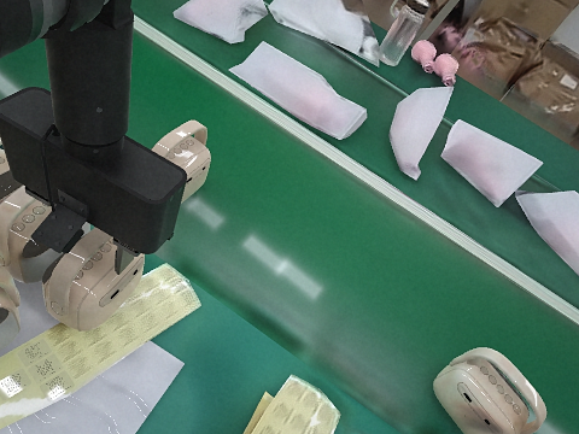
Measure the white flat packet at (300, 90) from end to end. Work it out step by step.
Physical size ≈ 30.2 cm
Endpoints: (248, 55), (356, 128)
Size in the image = sqrt((356 - 248)^2 + (128 - 55)^2) = 130 px
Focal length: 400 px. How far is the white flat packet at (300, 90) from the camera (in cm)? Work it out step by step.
Distance = focal length * physical size / size in the image = 400 * 30.2 / 130 = 92.9 cm
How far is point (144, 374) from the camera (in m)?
0.461
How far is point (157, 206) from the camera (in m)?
0.298
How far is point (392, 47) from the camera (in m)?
1.160
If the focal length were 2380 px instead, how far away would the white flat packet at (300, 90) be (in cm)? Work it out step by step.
Distance = focal length * physical size / size in the image = 2380 * 30.2 / 130 = 552.9 cm
